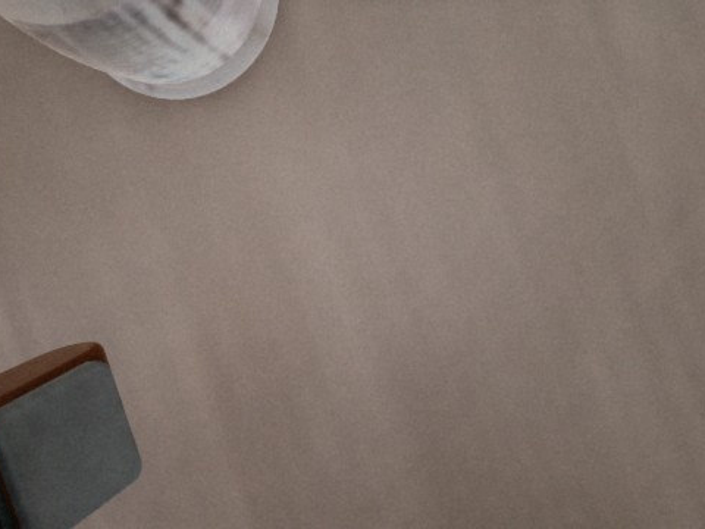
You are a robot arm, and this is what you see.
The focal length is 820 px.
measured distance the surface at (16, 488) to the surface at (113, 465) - 1.8 centimetres
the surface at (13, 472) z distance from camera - 12.1 centimetres
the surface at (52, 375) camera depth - 13.2 centimetres
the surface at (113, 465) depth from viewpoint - 13.6 centimetres
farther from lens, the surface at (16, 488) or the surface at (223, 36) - The surface at (223, 36)
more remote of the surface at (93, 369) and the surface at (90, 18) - The surface at (90, 18)
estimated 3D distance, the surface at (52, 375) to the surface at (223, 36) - 11.4 centimetres
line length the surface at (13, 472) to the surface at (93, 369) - 2.1 centimetres
